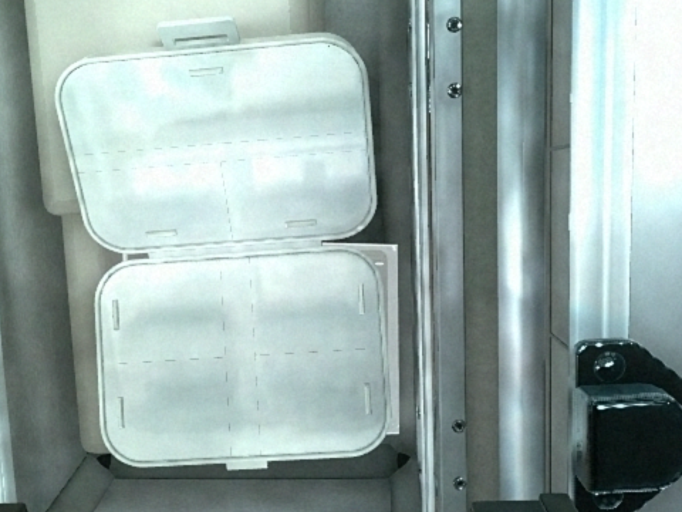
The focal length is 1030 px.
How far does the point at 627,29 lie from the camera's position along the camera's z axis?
0.174m

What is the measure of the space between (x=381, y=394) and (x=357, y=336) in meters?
0.023

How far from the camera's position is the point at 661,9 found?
175 millimetres

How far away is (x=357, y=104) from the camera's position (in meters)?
0.354

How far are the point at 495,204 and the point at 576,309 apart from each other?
0.514 feet

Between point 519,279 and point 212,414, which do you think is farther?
point 212,414

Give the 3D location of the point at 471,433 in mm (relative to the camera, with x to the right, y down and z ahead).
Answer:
(44, 60, 352)

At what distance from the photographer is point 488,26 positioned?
0.327 meters

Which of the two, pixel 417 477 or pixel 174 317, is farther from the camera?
pixel 417 477

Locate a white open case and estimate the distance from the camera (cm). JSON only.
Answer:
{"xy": [196, 125], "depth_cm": 35.8}

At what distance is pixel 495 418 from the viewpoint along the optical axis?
35.1 centimetres

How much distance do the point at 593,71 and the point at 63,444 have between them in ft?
1.084

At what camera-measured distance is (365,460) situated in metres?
0.479

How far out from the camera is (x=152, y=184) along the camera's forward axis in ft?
1.213

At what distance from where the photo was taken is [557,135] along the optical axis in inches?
12.13

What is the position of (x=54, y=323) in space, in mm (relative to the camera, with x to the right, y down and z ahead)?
(-122, 29, 433)

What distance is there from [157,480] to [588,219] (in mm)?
341

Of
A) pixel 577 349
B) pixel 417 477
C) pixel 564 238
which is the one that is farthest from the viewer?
pixel 417 477
